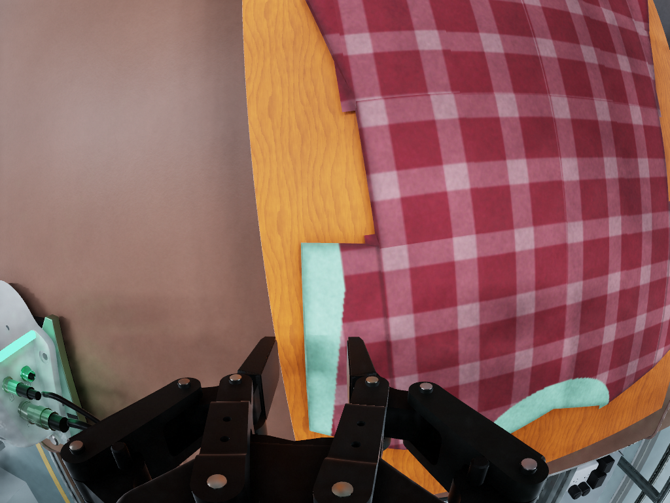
* **nearest to cam (the spot at pixel (19, 367)|the spot at pixel (370, 266)):** the spot at pixel (370, 266)
* **the spot at pixel (428, 100) camera depth:** 16.8 cm
* **closer to camera (the spot at pixel (404, 464) vs the spot at pixel (430, 95)):** the spot at pixel (430, 95)
* **farther target (the spot at pixel (133, 255), the spot at pixel (309, 491)):** the spot at pixel (133, 255)
* **spatial distance the spot at pixel (428, 100) to the spot at pixel (19, 367):** 44.1 cm
